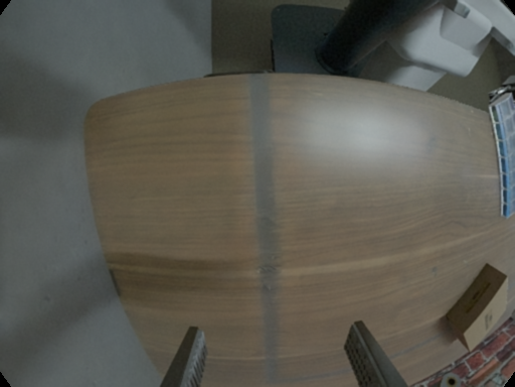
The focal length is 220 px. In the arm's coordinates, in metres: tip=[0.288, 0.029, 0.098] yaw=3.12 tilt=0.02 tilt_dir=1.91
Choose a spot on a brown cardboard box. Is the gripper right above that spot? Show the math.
Brown cardboard box: at (468, 309)
Going straight down, the gripper lands at: (267, 245)
Gap right in the picture ≈ 0.405 m
Gap up in the picture ≈ -0.169 m
Picture right, in the arm's axes = (cos(yaw), sin(yaw)) = (cos(3.12), sin(3.12)) = (-1.000, 0.022)
Picture up, in the arm's axes = (-sin(yaw), cos(yaw)) = (-0.022, -1.000)
Move = gap right · picture right + gap up · picture up = 0.405 · (-1.000, 0.022) + (-0.169) · (-0.022, -1.000) = (-0.401, 0.178) m
Target = tip + move = (0.288, 0.029) + (-0.401, 0.178) = (-0.113, 0.207) m
Length of the move = √((-0.401)² + 0.178²) = 0.439 m
Lined up (within 0.02 m)? 0.439 ≥ 0.02, so no
